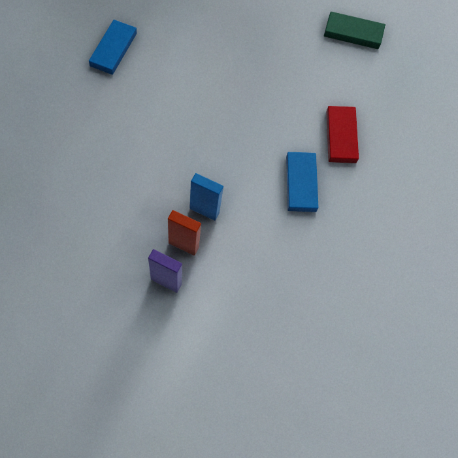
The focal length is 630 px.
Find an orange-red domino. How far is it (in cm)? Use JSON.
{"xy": [183, 238], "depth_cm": 41.3}
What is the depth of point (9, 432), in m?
0.393
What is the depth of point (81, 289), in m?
0.427
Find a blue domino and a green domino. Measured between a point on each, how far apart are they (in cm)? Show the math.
Blue domino: pixel (211, 197), depth ≈ 41.2 cm
Green domino: pixel (349, 32), depth ≈ 49.4 cm
Offset across the image ≈ 17.5 cm
Depth offset = 49.4 - 41.2 = 8.2 cm
Distance = √(offset across the image² + depth offset²) = √(17.5² + 8.2²) = 19.3 cm
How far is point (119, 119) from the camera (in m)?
0.476
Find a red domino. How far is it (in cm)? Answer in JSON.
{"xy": [340, 123], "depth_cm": 46.4}
